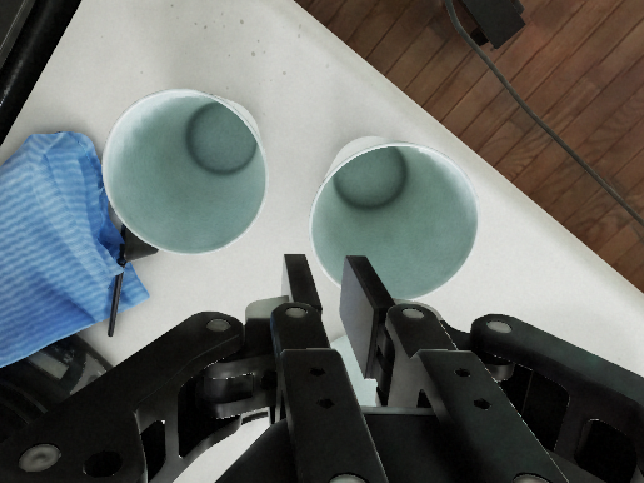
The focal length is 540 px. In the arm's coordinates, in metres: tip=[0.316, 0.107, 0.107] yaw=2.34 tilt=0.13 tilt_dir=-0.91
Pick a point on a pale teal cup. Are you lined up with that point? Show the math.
Pale teal cup: pixel (154, 182)
Where the gripper would land: (317, 193)
Error right in the picture ≈ -0.102 m
Error up in the picture ≈ -0.012 m, ignoring height (the point only appears above the landing spot because of the viewpoint)
Picture right, in the arm's axes = (cos(yaw), sin(yaw)) = (cos(2.34), sin(2.34)) = (-0.696, 0.718)
Picture up, in the arm's axes = (-sin(yaw), cos(yaw)) = (-0.718, -0.696)
Move = error right × picture right + error up × picture up = -0.102 × (-0.696, 0.718) + (-0.012) × (-0.718, -0.696) = (0.080, -0.065) m
New position = tip + move = (0.316, 0.107) + (0.080, -0.065) = (0.396, 0.042) m
Length of the move = √(0.080² + (-0.065)²) = 0.103 m
Lined up (within 0.02 m)? 0.103 ≥ 0.02, so no
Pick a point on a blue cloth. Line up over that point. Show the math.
Blue cloth: pixel (54, 242)
Where the gripper would land: (317, 193)
Error right in the picture ≈ -0.206 m
Error up in the picture ≈ -0.083 m
Picture right, in the arm's axes = (cos(yaw), sin(yaw)) = (cos(2.34), sin(2.34)) = (-0.696, 0.718)
Picture up, in the arm's axes = (-sin(yaw), cos(yaw)) = (-0.718, -0.696)
Move = error right × picture right + error up × picture up = -0.206 × (-0.696, 0.718) + (-0.083) × (-0.718, -0.696) = (0.203, -0.090) m
New position = tip + move = (0.316, 0.107) + (0.203, -0.090) = (0.519, 0.017) m
Length of the move = √(0.203² + (-0.090)²) = 0.222 m
Lined up to begin with (within 0.02 m)? 0.222 ≥ 0.02, so no
